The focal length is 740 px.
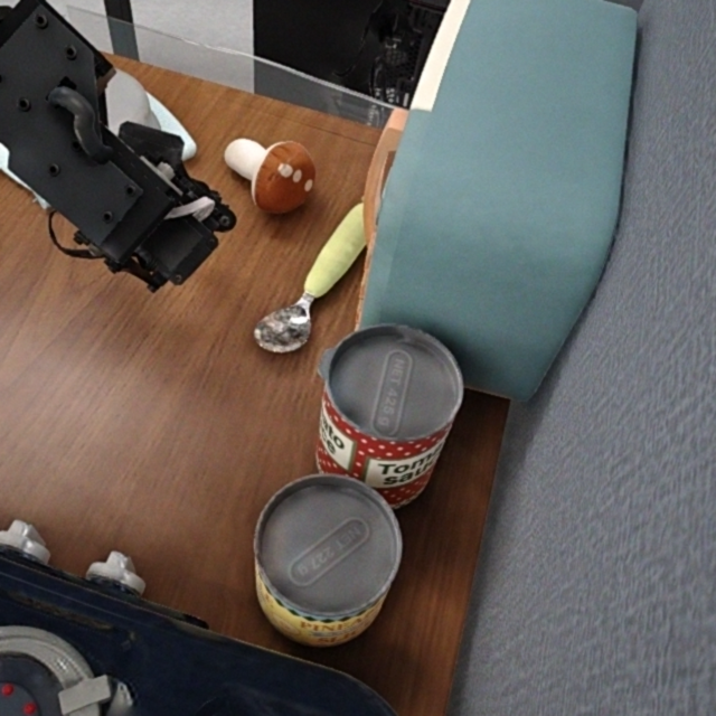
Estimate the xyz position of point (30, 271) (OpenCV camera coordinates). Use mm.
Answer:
(-207, -55, 470)

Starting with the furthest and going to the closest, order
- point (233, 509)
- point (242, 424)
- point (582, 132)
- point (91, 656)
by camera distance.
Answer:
point (242, 424) > point (233, 509) > point (582, 132) > point (91, 656)

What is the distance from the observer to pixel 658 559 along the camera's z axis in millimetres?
176

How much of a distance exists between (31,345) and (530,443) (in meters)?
0.293

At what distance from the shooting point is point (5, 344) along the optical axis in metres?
0.438

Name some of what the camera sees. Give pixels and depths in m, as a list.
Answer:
- red tomato sauce can [378, 423]: 0.346 m
- green-handled utensil [350, 243]: 0.488 m

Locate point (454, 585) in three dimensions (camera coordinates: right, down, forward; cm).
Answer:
(5.0, 11.8, 38.4)

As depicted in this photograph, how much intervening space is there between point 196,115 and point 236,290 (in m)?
0.175

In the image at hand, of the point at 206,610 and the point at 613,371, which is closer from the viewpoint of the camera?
the point at 613,371

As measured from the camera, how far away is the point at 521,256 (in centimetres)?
33.6

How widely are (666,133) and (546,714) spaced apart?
0.727 ft

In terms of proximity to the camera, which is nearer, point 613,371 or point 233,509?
point 613,371

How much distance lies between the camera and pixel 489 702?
304mm

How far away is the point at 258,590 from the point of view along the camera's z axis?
35.2 cm

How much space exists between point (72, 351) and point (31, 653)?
189 mm

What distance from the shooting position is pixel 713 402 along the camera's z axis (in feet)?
0.566

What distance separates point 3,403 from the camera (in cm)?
41.6

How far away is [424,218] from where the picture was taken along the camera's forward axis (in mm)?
335
